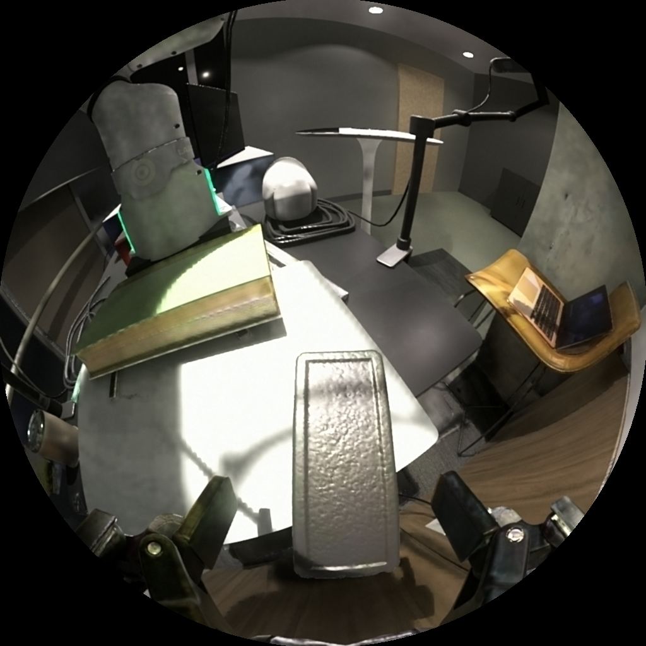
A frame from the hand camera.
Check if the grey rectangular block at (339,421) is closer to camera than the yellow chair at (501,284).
Yes.
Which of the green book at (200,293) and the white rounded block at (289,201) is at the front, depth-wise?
The green book.
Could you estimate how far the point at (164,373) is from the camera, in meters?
About 0.149 m.
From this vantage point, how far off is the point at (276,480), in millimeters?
About 108 mm.
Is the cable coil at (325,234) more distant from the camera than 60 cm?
No.
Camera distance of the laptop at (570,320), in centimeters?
About 38.9 cm.
